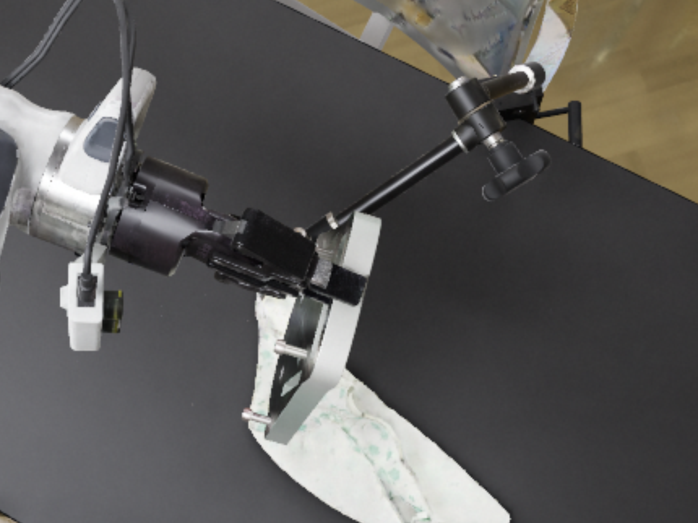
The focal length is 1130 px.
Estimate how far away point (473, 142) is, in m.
1.097
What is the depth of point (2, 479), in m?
1.265
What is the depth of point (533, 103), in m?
1.300
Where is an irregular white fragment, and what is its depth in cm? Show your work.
Position in the image: (343, 432)
Edges: (345, 514), (417, 429)
Size in the image = sqrt((417 - 345)^2 + (514 - 429)^2) = 111 px
Physical size: about 12.2 cm
Depth = focal length * physical size / size in the image = 1130 * 12.2 / 111 = 124.2 cm
